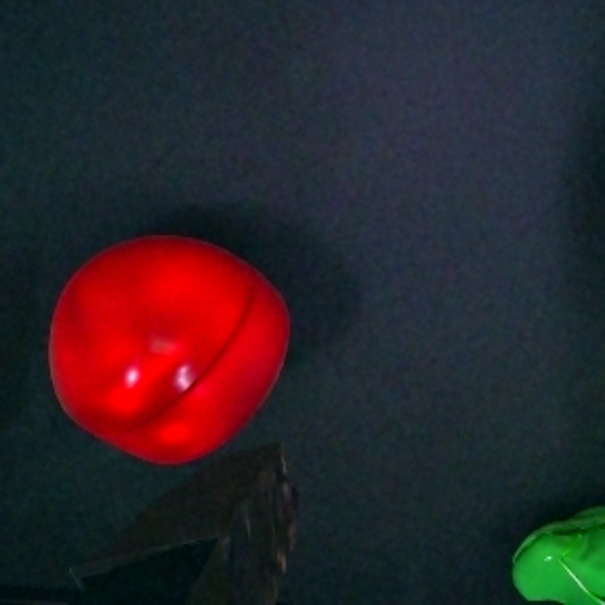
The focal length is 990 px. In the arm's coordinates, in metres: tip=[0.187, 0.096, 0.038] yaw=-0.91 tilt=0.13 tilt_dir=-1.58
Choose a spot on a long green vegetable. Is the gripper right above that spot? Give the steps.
Long green vegetable: pixel (582, 574)
Going straight down, the gripper lands at: (421, 115)
Gap right in the image ≈ 0.047 m
Gap up in the image ≈ -0.137 m
Image right, in the arm's axes = (cos(yaw), sin(yaw)) = (cos(-0.91), sin(-0.91)) = (0.614, -0.790)
Image up, in the arm's axes = (-sin(yaw), cos(yaw)) = (0.790, 0.614)
Move = gap right × image right + gap up × image up = 0.047 × (0.614, -0.790) + (-0.137) × (0.790, 0.614) = (-0.079, -0.121) m
Target = tip + move = (0.187, 0.096) + (-0.079, -0.121) = (0.108, -0.025) m
Distance to move = √((-0.079)² + (-0.121)²) = 0.145 m
Lined up (within 0.02 m)? 0.145 ≥ 0.02, so no
